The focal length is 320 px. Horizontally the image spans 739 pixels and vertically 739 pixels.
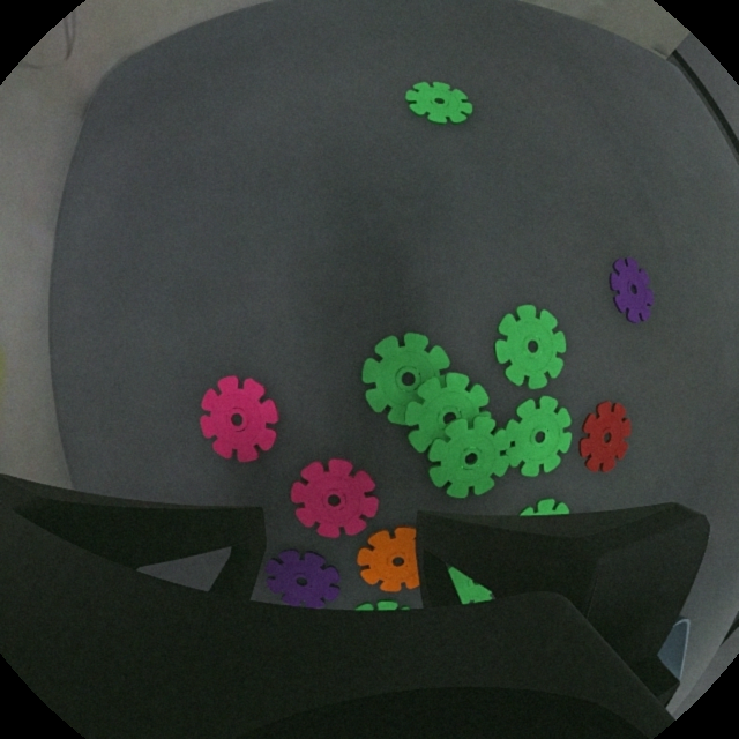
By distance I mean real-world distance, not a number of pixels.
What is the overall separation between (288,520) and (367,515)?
0.032 meters

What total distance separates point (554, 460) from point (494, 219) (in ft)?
0.331

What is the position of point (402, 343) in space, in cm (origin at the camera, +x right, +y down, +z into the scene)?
(1.2, -0.9, 11.4)

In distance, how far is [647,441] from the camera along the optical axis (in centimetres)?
11.5

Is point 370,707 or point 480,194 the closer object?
point 370,707

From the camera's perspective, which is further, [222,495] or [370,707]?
[222,495]

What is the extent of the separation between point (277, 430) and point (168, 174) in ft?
0.436

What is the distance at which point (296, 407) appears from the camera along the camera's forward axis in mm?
114

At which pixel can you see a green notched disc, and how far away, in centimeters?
(554, 342), 11.2 centimeters

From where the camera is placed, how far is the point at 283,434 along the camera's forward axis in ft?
0.373

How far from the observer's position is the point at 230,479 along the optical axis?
113mm

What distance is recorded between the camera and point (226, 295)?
0.114 metres

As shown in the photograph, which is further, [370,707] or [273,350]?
[273,350]

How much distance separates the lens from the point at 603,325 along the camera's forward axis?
0.115 m

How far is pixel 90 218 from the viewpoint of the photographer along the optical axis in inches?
4.47

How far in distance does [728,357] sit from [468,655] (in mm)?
255

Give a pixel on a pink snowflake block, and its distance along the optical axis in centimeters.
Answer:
(331, 485), 11.2 centimeters

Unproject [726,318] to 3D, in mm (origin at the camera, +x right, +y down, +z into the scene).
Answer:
(239, -34, 116)

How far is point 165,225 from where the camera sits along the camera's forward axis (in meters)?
0.114
